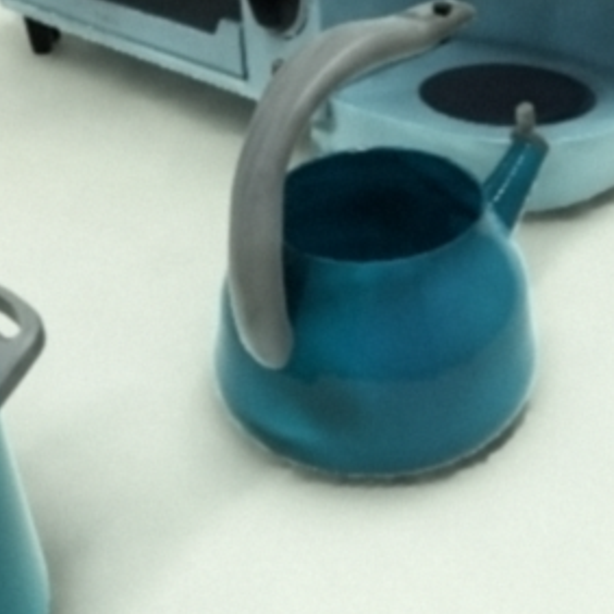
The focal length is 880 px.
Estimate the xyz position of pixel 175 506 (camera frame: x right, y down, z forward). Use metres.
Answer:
(-0.043, 0.066, 0.284)

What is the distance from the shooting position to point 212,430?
31.3 cm

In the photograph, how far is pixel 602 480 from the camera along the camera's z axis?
0.927 feet

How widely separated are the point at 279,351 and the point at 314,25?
0.216m

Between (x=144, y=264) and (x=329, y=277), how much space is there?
164mm

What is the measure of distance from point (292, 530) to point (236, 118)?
0.327m

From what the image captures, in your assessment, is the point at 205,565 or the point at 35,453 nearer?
the point at 205,565

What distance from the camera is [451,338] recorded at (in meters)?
0.267

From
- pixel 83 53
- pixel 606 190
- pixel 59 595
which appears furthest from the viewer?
pixel 83 53

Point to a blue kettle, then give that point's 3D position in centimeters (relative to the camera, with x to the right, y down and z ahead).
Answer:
(340, 295), at (1.0, -0.3, 26.6)

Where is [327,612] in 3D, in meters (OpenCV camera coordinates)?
(0.006, 0.088, 0.246)

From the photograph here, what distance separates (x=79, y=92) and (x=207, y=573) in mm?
411

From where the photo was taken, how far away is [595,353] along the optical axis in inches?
13.28

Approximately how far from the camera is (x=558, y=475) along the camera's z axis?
0.936ft

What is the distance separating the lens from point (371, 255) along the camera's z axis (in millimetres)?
378

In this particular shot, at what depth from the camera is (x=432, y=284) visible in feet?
0.872

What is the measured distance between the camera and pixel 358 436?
0.274 metres

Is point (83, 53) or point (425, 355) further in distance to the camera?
point (83, 53)
